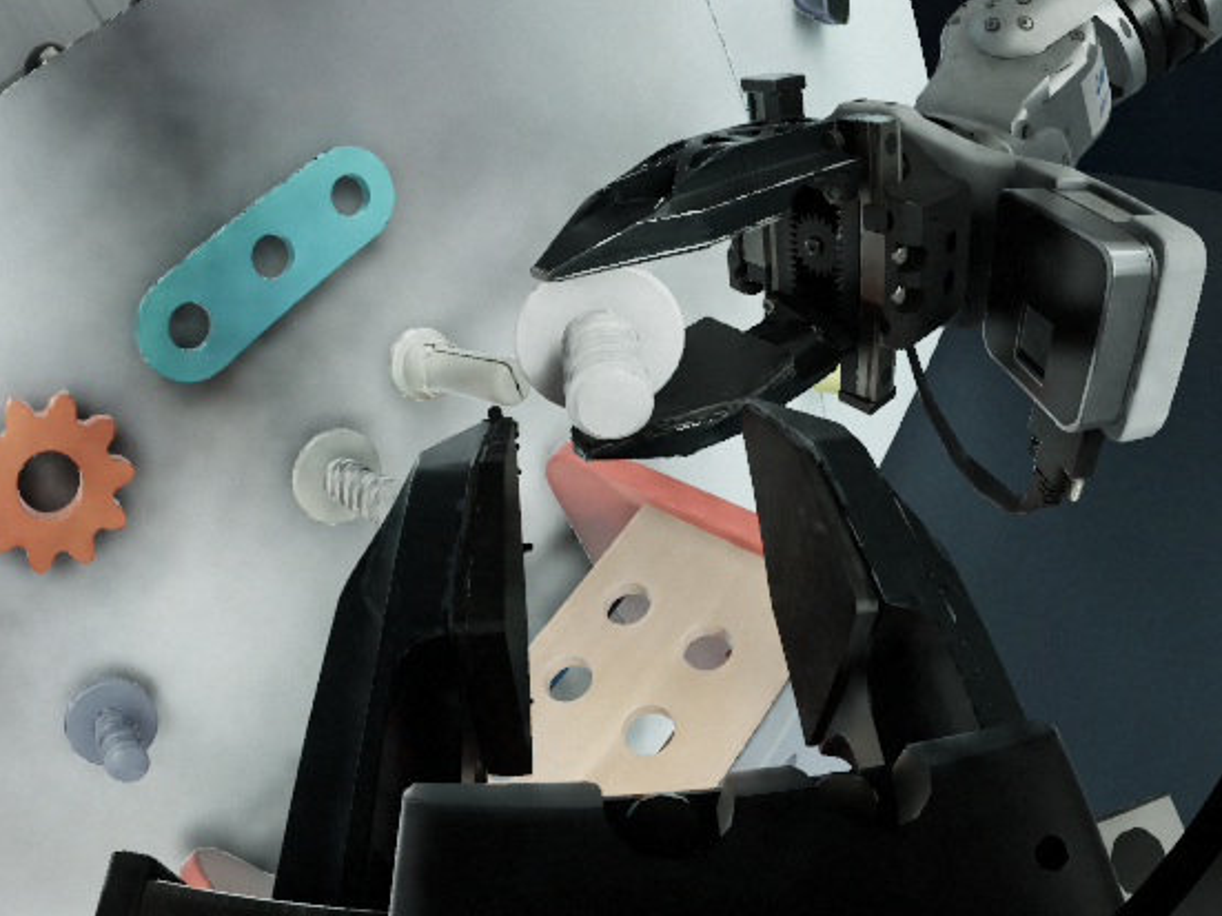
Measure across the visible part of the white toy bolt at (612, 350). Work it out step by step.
True span ≈ 3.4 cm
Edge pixels: (523, 301), (667, 380)
Span in pixels = √((667 − 523)² + (380 − 301)²) = 164 px
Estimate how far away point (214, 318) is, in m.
0.199
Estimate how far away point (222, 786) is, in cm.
24.2
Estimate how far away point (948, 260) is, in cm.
13.7
